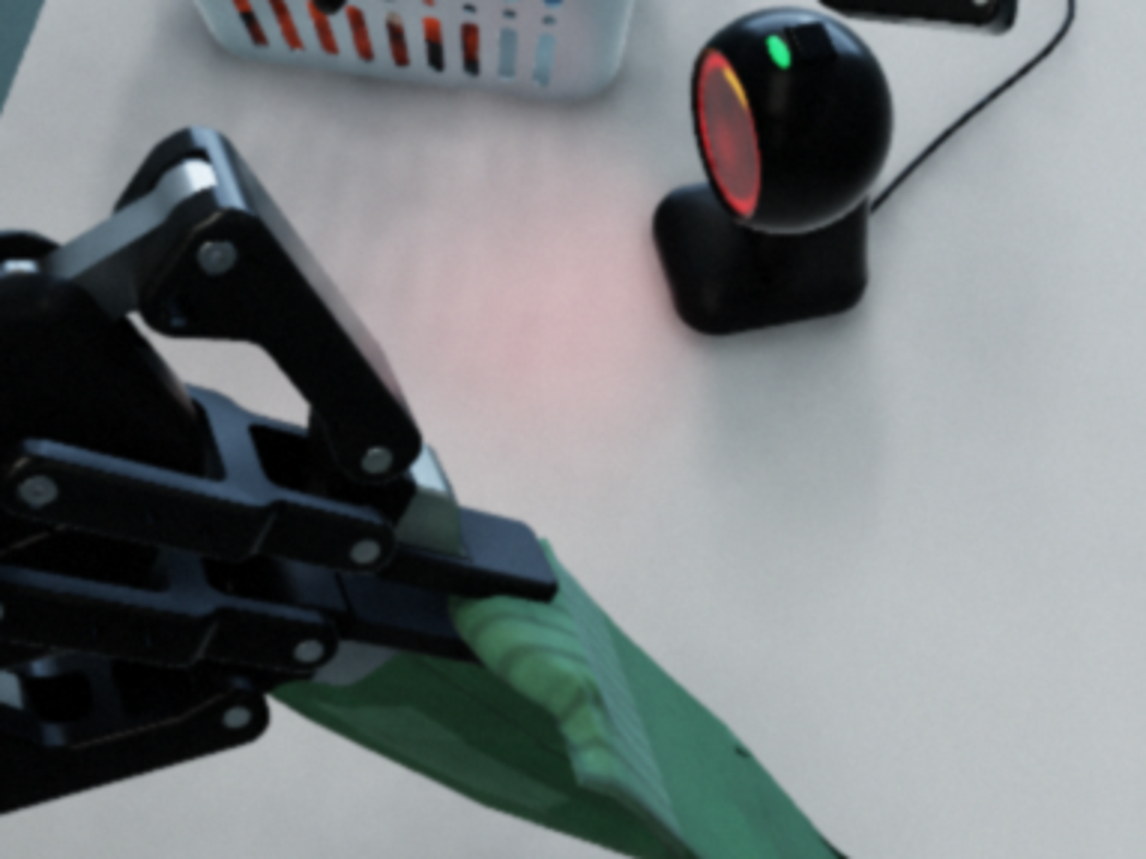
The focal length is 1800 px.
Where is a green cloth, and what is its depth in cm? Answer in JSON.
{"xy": [558, 704], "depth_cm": 33.7}
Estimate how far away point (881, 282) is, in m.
0.910
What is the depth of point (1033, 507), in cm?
86.6
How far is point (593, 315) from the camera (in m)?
0.887
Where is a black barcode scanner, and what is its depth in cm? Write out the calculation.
Position in the image: (821, 88)
Endpoints: (747, 331), (800, 6)
Size in the image = √((800 - 747)² + (331 - 6)²) = 329 px
Physical size ≈ 15.5 cm
Distance = focal length × physical size / size in the image = 1800 × 15.5 / 329 = 84.8 cm
